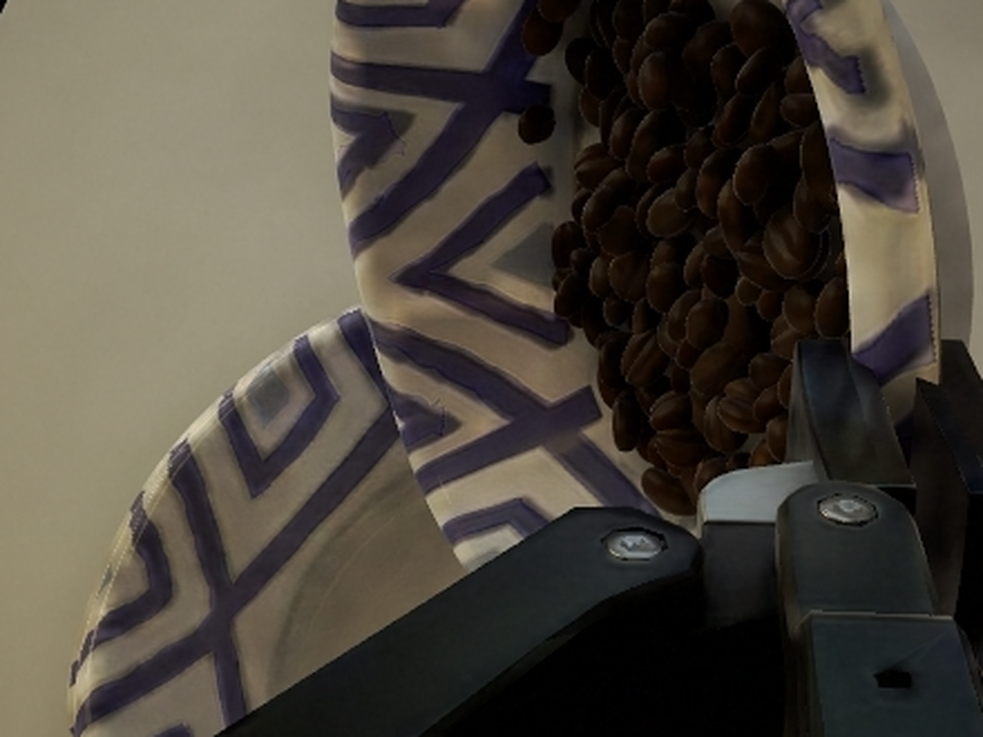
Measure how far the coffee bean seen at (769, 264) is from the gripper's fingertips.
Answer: 5.1 centimetres
